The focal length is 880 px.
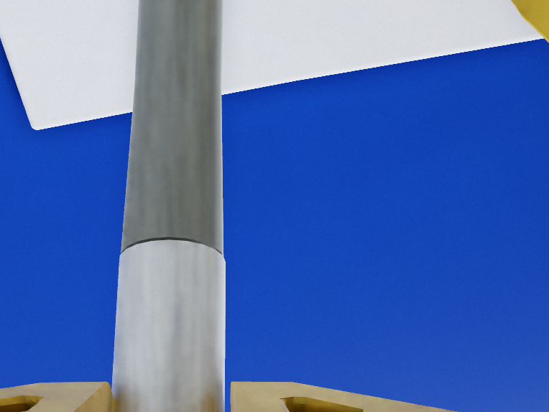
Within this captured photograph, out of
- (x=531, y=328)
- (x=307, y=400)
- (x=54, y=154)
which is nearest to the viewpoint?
(x=307, y=400)

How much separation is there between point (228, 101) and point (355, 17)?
0.02m

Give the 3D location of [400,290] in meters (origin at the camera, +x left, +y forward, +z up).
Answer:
(-0.023, 0.159, -0.015)

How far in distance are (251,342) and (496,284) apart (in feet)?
0.15

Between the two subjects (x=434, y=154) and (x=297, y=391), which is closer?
(x=297, y=391)

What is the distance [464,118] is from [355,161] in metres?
0.02

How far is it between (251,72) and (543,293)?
0.231 feet

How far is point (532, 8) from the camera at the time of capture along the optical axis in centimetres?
8.1

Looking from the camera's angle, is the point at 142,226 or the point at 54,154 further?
the point at 54,154

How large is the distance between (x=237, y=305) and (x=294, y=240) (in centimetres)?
1.9

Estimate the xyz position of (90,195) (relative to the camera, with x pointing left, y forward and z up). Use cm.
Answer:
(3.1, 14.5, 0.2)

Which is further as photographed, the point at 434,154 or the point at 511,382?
the point at 511,382

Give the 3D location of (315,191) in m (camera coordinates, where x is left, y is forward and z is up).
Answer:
(-0.007, 0.146, 0.002)

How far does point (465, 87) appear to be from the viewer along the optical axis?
135 mm

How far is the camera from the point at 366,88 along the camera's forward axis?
0.13m

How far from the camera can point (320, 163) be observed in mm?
142

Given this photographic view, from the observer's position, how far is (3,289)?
157mm

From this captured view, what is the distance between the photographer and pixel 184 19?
9.0 cm

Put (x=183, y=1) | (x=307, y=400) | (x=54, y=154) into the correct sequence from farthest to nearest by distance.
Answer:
(x=54, y=154) → (x=183, y=1) → (x=307, y=400)

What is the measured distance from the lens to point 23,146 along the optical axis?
0.457 ft

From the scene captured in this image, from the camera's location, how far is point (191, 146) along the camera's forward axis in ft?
0.28

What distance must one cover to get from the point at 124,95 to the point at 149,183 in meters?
0.05

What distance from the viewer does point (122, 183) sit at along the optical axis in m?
0.14
